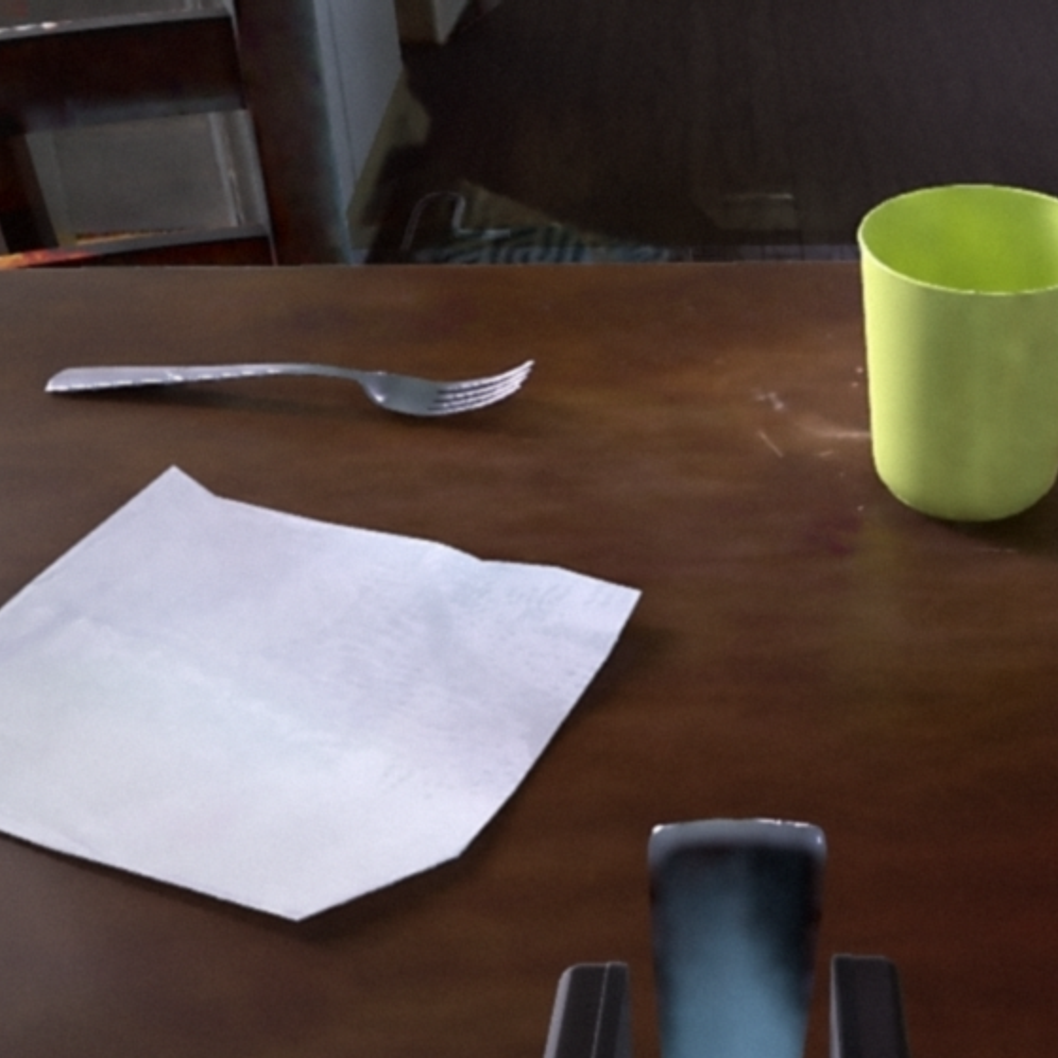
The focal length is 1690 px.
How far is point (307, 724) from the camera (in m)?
0.454
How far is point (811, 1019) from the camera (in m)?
0.379
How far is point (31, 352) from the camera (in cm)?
62.7
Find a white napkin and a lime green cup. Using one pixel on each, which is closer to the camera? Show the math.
White napkin: at (248, 784), depth ≈ 43.5 cm
Lime green cup: at (977, 354), depth ≈ 49.0 cm
Comparison: 43.5 < 49.0
Closer to the camera: white napkin
